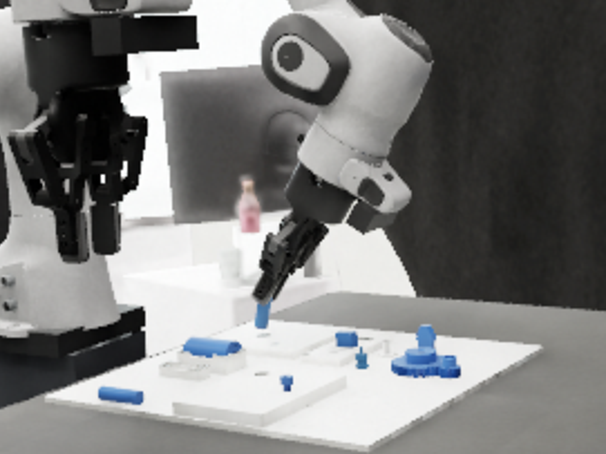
Prompt: Which lies at a shorter distance from the camera: the large blue gear located at <401, 365> or the spot at pixel <95, 372>?
A) the spot at pixel <95, 372>
B) the large blue gear located at <401, 365>
Response: B) the large blue gear located at <401, 365>

Prompt: The white task board located at <376, 403> is how far from the camera?
A) 1.24 m
B) 0.57 m
Response: A) 1.24 m

Prompt: distance from the large blue gear located at <401, 365> to the white task board located at <376, 403>?
A) 0.11 m
B) 0.48 m
C) 0.29 m
D) 0.18 m
Response: A) 0.11 m

Prompt: From the viewpoint of this shot, is the spot at pixel <25, 417> under 0.7 m away?
A) Yes
B) No
Response: B) No

Prompt: Range to the spot at pixel <341, 27>?
A) 1.38 m
B) 0.83 m
Response: A) 1.38 m

Prompt: the depth at the spot at pixel <32, 224>?
A) 1.08 m
B) 0.76 m
C) 1.55 m
Response: C) 1.55 m

Prompt: How far into the scene is the spot at pixel <381, 157>, counting from the camera?
A) 1.41 m
B) 2.44 m
C) 4.21 m
Response: A) 1.41 m

